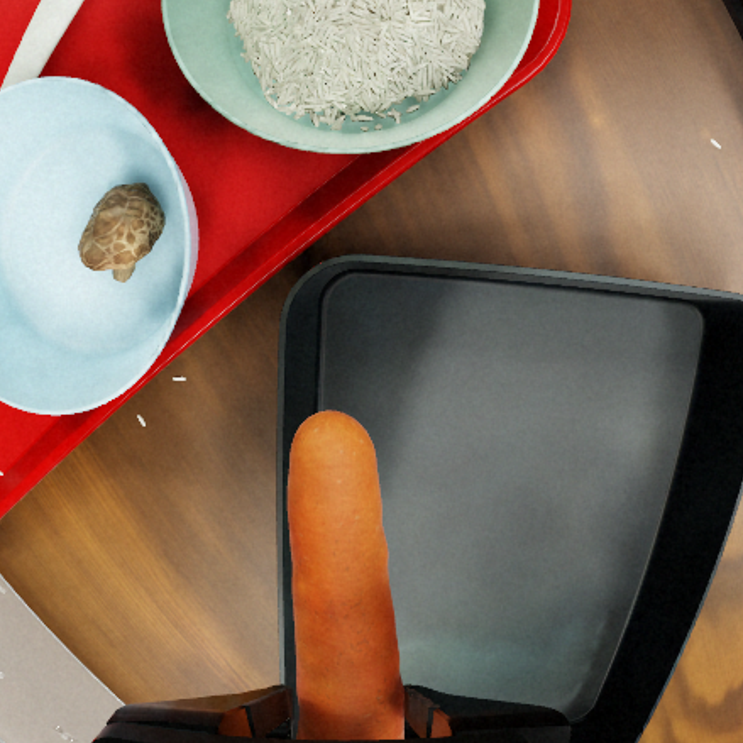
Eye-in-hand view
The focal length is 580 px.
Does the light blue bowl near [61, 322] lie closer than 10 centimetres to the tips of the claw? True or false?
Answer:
False.
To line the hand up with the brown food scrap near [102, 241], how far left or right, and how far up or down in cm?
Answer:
8.8 to the left, 14.7 up
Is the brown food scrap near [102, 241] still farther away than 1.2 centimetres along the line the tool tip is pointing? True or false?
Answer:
True.
